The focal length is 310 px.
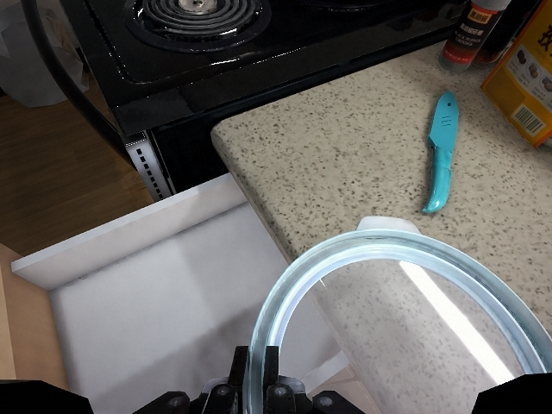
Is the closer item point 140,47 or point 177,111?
point 177,111

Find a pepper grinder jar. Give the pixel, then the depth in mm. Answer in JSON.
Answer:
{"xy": [479, 20], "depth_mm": 376}

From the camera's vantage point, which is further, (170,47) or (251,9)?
(251,9)

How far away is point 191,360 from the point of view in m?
0.346

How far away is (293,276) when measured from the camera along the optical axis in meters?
0.208

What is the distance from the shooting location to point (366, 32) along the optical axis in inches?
15.41

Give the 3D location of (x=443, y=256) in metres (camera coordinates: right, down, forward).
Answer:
(0.123, 0.036, 0.226)

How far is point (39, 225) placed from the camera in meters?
1.224

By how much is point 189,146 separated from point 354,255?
0.250 metres

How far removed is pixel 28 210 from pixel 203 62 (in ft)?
4.294

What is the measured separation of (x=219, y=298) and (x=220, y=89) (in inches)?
9.75

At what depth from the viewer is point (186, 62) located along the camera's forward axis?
0.347 metres

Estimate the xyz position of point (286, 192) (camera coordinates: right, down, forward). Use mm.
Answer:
(11, -15, 318)

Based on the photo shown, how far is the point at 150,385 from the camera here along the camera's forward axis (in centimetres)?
33.2

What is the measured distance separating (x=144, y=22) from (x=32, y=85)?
1.499 m

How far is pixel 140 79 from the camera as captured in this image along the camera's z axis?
328 mm

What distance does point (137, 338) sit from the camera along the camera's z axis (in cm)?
35.5

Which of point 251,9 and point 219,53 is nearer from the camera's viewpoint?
point 219,53

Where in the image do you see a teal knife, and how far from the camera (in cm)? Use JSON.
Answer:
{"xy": [439, 172], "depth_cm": 32.5}
